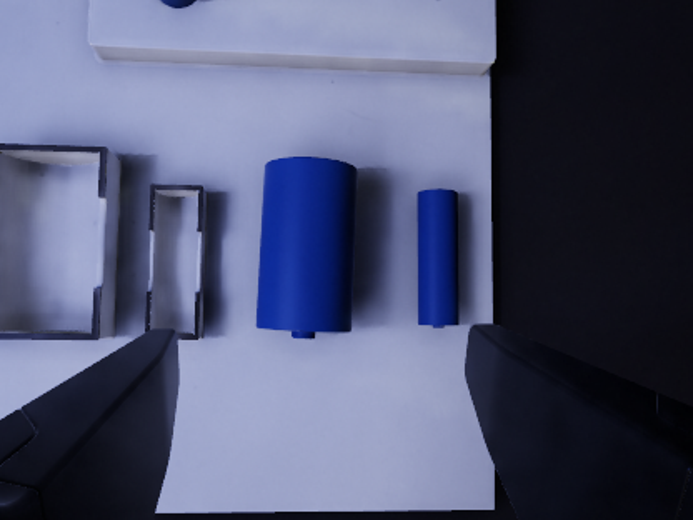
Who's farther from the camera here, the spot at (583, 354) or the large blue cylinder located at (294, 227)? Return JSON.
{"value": "spot at (583, 354)"}
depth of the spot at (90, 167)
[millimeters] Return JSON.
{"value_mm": 228}
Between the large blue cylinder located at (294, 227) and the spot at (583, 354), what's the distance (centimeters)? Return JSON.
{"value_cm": 13}
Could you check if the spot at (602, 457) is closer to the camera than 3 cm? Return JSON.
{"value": false}
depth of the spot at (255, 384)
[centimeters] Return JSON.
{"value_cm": 23}
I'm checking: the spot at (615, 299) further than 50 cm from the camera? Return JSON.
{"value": false}
